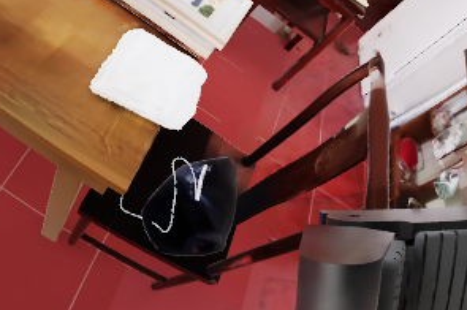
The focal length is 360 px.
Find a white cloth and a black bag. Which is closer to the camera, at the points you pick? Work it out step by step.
White cloth: pixel (149, 92), depth ≈ 63.3 cm
Black bag: pixel (208, 211), depth ≈ 78.3 cm
Compare the depths: 63.3 < 78.3
Closer to the camera: white cloth
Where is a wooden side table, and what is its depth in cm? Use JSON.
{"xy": [307, 7], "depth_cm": 188.7}
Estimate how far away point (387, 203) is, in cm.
47.4
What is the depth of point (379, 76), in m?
0.664
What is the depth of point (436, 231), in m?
0.063
